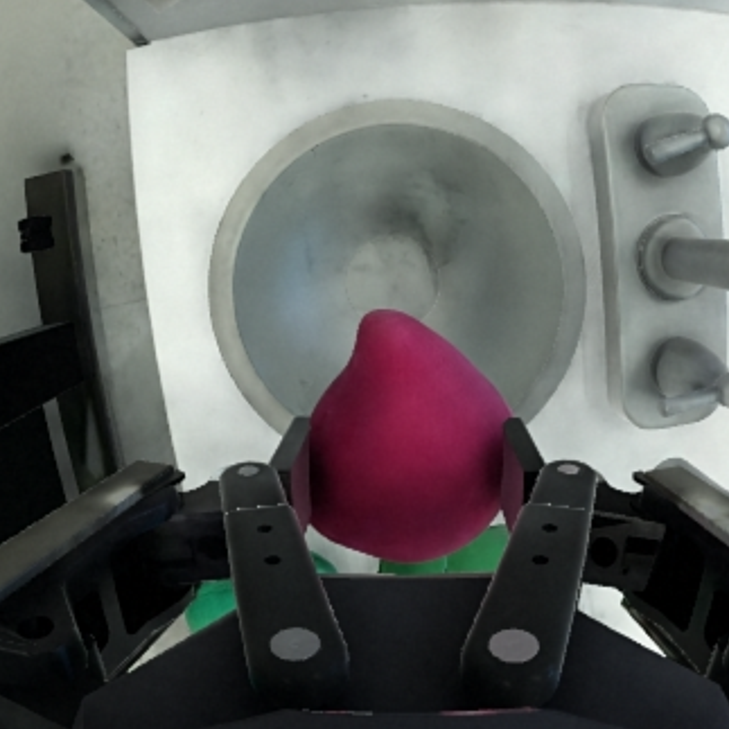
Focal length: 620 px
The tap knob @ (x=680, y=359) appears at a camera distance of 0.241 m.
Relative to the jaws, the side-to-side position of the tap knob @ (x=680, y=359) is 0.114 m to the right.
